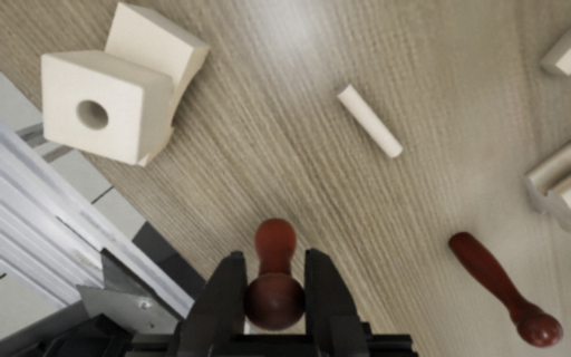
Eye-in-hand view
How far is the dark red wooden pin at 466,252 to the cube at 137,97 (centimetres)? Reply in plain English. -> roughly 20 centimetres
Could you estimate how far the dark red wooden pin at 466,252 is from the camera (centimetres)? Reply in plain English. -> Maybe 17 centimetres.
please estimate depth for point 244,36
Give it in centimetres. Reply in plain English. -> Depth: 13 centimetres.
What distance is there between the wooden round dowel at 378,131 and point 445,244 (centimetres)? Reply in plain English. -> I get 11 centimetres.
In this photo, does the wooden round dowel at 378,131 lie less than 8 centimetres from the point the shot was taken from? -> no
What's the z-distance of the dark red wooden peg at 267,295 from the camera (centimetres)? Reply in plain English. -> 11 centimetres, roughly.
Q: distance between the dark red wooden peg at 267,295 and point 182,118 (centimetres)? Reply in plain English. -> I get 10 centimetres.
